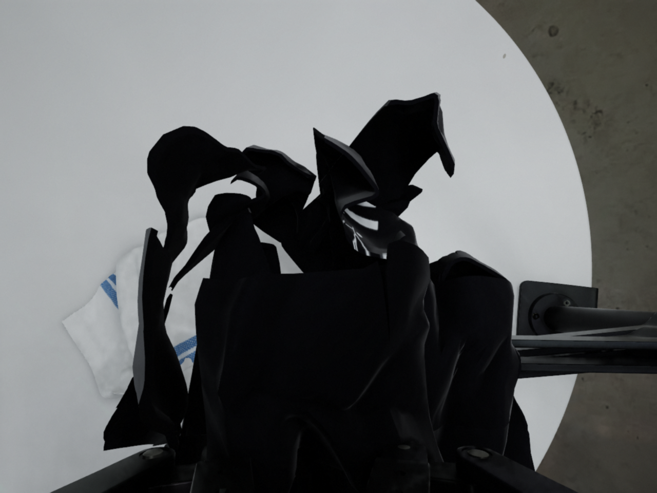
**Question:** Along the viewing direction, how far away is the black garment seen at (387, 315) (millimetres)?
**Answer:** 125 mm.

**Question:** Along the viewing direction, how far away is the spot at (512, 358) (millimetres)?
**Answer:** 204 mm.

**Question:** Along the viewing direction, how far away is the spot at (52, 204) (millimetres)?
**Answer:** 494 mm.

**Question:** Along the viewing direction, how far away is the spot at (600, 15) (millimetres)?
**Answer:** 1229 mm.

